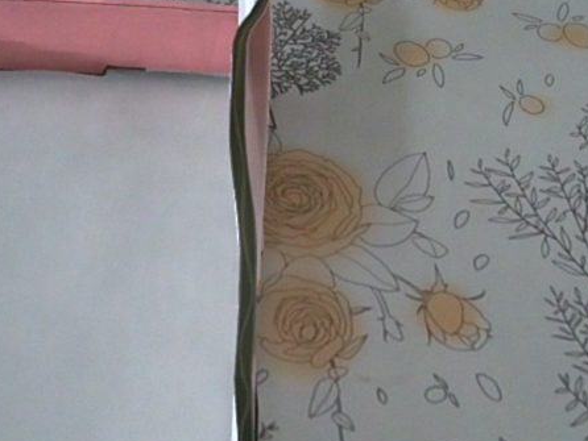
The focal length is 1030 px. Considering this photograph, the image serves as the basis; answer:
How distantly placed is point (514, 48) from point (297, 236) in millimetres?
115

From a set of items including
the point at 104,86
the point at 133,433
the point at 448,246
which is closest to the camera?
the point at 133,433

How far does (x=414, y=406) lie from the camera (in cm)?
25.6

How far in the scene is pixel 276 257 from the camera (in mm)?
282

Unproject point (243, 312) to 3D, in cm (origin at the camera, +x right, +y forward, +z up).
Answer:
(-0.3, 5.4, -0.5)

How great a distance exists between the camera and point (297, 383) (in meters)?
0.257

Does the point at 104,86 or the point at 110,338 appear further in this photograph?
the point at 104,86

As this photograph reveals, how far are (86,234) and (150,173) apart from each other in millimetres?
28

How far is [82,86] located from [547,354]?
0.157m

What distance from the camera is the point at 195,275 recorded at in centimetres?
27.2

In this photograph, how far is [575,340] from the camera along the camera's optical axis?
273 mm

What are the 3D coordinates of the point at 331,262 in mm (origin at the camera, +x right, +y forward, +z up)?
(10, 282, -11)

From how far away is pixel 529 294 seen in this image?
0.282 metres

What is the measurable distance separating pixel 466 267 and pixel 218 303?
0.070 m

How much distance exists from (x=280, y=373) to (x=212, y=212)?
5.3cm

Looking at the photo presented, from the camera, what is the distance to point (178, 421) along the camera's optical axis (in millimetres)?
244

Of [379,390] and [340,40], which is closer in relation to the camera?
[379,390]

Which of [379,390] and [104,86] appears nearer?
[379,390]

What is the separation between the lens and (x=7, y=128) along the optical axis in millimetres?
300

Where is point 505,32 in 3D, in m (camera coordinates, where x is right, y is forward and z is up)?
(0.072, 0.354, 0.065)

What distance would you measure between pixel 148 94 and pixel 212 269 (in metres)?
0.070

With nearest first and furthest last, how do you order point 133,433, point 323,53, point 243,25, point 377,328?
point 243,25 → point 133,433 → point 377,328 → point 323,53

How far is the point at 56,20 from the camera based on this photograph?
301 millimetres
